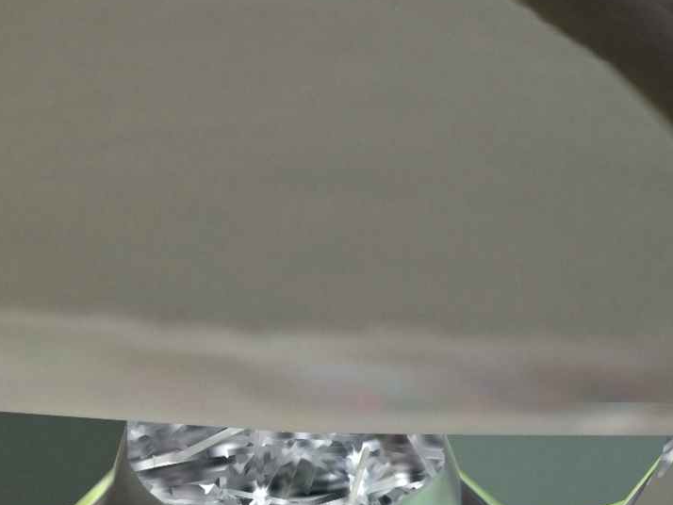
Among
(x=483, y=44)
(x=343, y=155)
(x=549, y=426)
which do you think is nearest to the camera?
(x=549, y=426)

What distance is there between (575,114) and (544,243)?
0.025 m

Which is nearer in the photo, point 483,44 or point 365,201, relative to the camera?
point 365,201

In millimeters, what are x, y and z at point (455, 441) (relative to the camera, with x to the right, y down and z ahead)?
(8, 13, 81)

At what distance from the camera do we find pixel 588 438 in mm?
79

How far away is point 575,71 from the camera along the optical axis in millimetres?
111

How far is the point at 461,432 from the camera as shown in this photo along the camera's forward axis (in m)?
0.065

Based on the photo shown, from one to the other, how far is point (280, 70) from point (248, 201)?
3.0 cm

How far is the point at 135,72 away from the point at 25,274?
5.2 centimetres

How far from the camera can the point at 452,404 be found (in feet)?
0.206

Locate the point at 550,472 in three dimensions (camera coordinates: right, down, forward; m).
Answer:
(0.015, 0.015, 0.079)

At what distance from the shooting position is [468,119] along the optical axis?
97 mm

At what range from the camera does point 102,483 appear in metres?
0.078

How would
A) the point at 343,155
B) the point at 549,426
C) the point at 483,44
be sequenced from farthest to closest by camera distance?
the point at 483,44 → the point at 343,155 → the point at 549,426

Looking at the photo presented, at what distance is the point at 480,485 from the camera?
0.260 ft

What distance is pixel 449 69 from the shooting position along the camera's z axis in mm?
107

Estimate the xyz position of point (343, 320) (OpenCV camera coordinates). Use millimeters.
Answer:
(0, 4, 66)

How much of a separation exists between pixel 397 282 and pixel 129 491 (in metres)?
0.044

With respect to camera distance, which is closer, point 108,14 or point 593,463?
point 593,463

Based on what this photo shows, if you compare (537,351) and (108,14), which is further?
(108,14)

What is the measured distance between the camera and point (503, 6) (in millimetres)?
125
